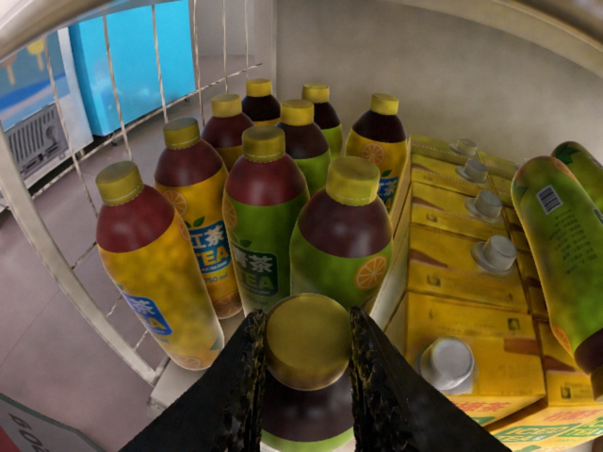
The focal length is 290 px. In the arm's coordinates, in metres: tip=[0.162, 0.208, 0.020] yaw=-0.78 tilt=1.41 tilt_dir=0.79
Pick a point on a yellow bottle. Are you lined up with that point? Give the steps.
Yellow bottle: at (159, 297)
Where the gripper would land if lowered straight down: (305, 339)
Gap right in the picture ≈ -0.104 m
Gap up in the picture ≈ 0.061 m
Picture right, in the arm's axes = (cos(yaw), sin(yaw)) = (cos(-0.78), sin(-0.78)) = (0.711, -0.703)
Picture up, in the arm's axes = (-sin(yaw), cos(yaw)) = (0.703, 0.711)
Move = gap right * picture right + gap up * picture up = -0.104 * (0.711, -0.703) + 0.061 * (0.703, 0.711) = (-0.031, 0.116) m
Target = tip + move = (0.162, 0.208) + (-0.031, 0.116) = (0.131, 0.324) m
Length of the move = sqrt((-0.031)^2 + 0.116^2) = 0.120 m
Lined up (within 0.02 m)? 0.120 >= 0.02, so no
